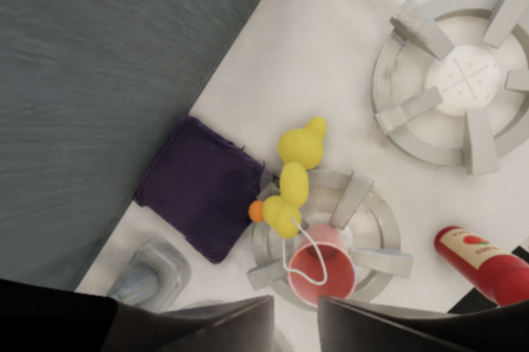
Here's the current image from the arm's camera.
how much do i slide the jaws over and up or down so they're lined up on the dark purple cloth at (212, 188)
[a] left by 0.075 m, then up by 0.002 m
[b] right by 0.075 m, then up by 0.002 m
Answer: [a] left by 0.075 m, then up by 0.002 m
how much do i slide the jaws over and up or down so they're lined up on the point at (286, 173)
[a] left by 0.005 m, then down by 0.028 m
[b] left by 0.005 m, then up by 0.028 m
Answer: [b] left by 0.005 m, then up by 0.028 m
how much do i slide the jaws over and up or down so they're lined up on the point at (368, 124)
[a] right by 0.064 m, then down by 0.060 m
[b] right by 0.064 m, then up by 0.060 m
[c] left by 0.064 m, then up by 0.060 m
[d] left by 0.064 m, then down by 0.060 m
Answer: [b] right by 0.064 m, then up by 0.060 m
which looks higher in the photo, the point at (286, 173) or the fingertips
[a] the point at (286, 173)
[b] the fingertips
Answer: [a] the point at (286, 173)
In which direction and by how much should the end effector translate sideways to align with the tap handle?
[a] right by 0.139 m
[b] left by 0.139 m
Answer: [b] left by 0.139 m
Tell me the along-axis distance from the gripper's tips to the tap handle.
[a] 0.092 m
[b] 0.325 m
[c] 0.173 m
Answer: [a] 0.092 m
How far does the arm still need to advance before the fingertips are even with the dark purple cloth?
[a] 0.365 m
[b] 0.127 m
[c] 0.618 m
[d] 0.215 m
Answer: [b] 0.127 m
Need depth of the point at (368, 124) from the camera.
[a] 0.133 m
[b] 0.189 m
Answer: [b] 0.189 m
